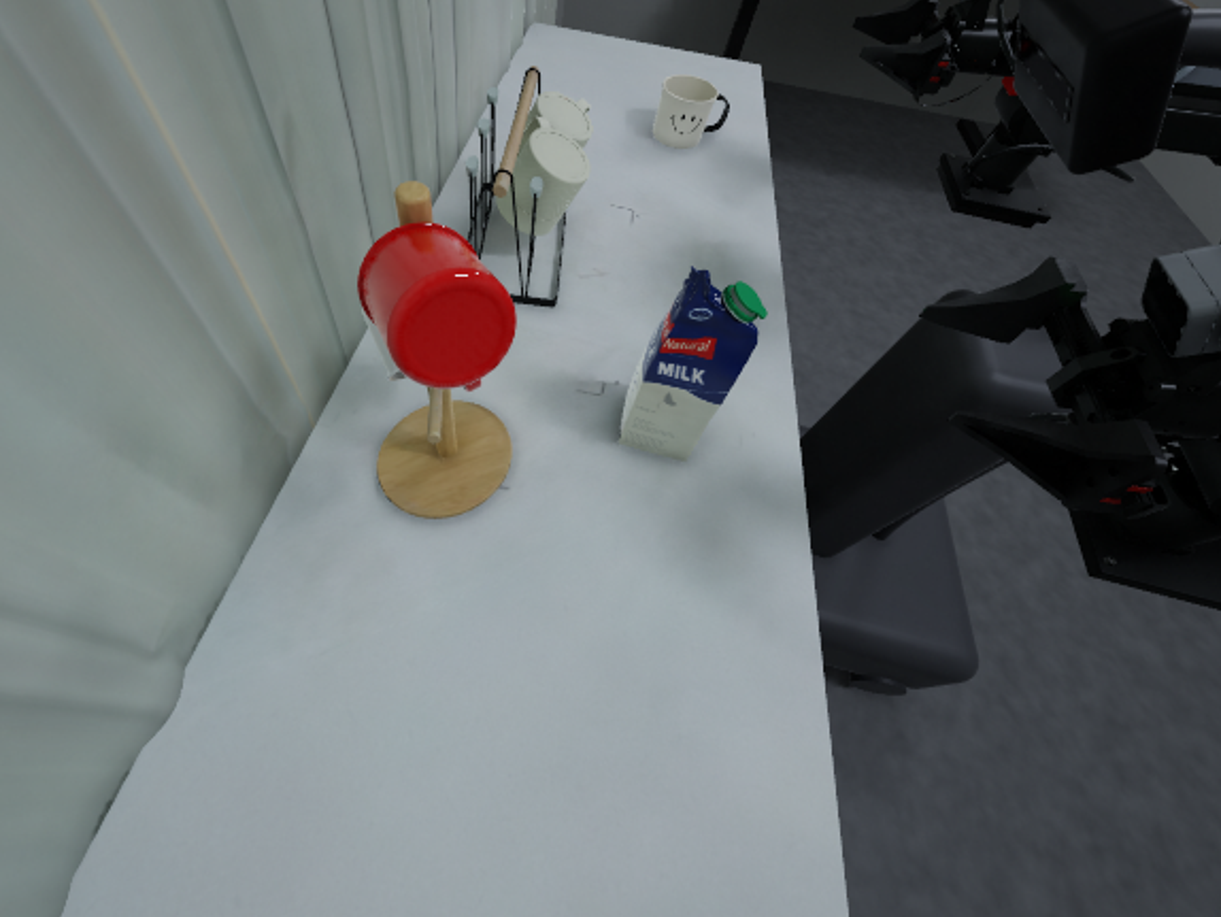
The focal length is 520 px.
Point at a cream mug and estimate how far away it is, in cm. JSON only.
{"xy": [556, 103], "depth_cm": 66.2}
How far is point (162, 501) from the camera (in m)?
0.36
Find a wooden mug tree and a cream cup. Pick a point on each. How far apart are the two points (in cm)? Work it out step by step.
Wooden mug tree: at (441, 447), depth ~ 50.7 cm
Cream cup: at (675, 113), depth ~ 87.2 cm
Offset in the image plane ~ 60.3 cm
Depth offset = 87.2 - 50.7 = 36.5 cm
Distance = sqrt(offset in the image plane**2 + depth offset**2) = sqrt(60.3**2 + 36.5**2) = 70.5 cm
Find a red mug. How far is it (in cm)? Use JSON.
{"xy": [437, 330], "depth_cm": 25.4}
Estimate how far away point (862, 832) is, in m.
0.98
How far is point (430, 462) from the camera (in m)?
0.52
